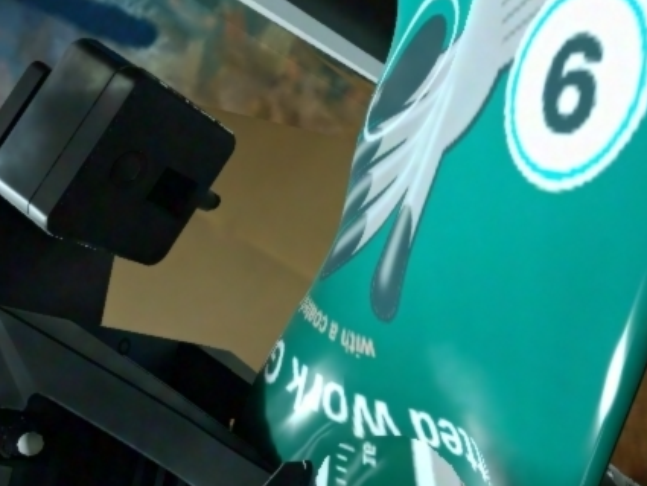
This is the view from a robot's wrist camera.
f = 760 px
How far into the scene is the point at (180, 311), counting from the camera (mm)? 882 millimeters.
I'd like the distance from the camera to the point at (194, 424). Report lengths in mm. 146 millimeters.
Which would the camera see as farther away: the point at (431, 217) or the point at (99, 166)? The point at (99, 166).
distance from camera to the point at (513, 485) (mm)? 76 millimeters.
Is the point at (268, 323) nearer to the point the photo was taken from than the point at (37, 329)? No.
